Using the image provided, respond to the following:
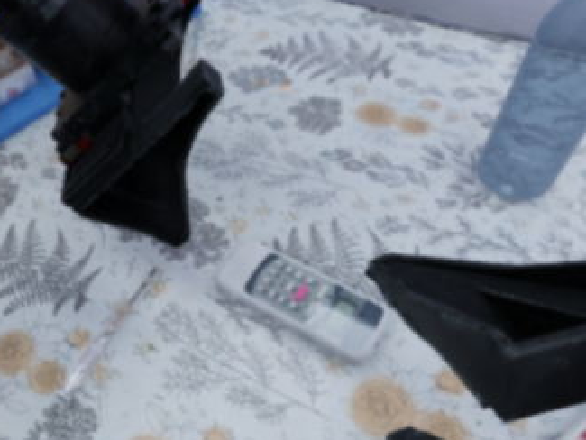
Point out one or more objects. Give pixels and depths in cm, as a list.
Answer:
- white remote control (283,294): 43.3 cm
- translucent bottle (561,98): 43.9 cm
- translucent screwdriver (89,361): 39.0 cm

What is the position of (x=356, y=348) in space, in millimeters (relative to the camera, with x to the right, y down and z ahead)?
(43, 95, 409)

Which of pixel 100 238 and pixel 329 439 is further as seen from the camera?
pixel 100 238

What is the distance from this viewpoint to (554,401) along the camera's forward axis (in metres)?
0.134

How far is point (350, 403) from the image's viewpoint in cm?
40.0

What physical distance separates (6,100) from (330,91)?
1.214 feet

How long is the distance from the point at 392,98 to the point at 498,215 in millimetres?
175

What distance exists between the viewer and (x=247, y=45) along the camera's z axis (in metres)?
0.672

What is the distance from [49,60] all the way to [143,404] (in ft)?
0.844

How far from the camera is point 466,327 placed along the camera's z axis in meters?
0.140

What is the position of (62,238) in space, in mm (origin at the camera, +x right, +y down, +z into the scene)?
(-217, 18, 475)

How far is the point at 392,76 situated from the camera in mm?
638

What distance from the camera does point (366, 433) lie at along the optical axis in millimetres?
388

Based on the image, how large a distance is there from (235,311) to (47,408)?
16.5 cm

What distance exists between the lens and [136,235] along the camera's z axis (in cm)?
48.2

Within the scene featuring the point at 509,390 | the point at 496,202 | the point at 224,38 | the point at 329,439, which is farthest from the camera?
the point at 224,38

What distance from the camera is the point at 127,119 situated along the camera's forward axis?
25.4cm

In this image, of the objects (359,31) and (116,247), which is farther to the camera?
(359,31)
